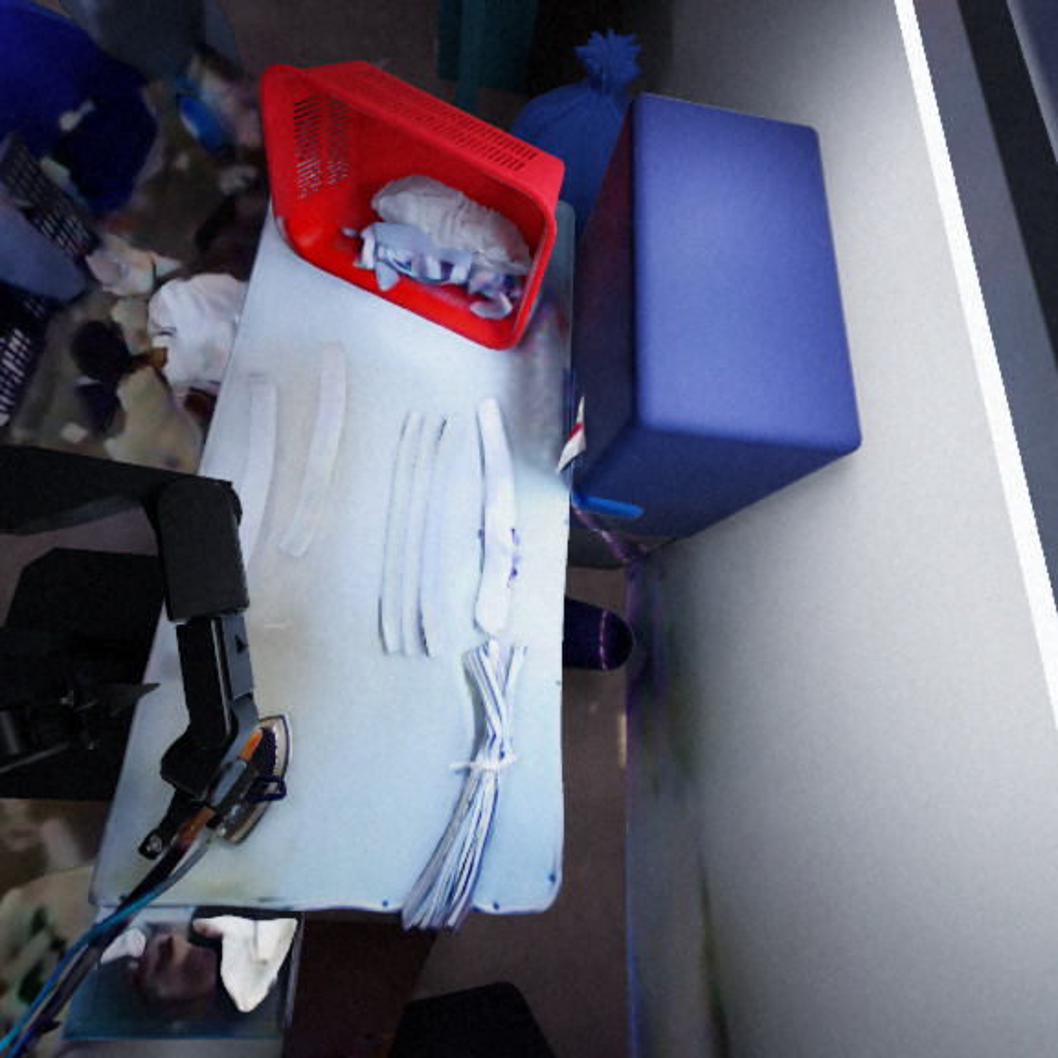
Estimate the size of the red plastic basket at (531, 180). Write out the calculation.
Real size ≈ 57.9 cm
Edge pixels: (262, 127), (547, 262)
Size in pixels = √((547 - 262)² + (262 - 127)²) = 315 px
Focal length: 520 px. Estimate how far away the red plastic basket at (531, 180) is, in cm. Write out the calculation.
Distance from the camera = focal length × real size / size in pixels = 520 × 57.9 / 315 = 95.6 cm
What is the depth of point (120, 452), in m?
1.689
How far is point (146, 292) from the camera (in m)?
1.812
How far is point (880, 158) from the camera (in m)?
0.873
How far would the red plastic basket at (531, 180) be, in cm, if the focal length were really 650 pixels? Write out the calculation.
Distance from the camera = focal length × real size / size in pixels = 650 × 57.9 / 315 = 119.5 cm
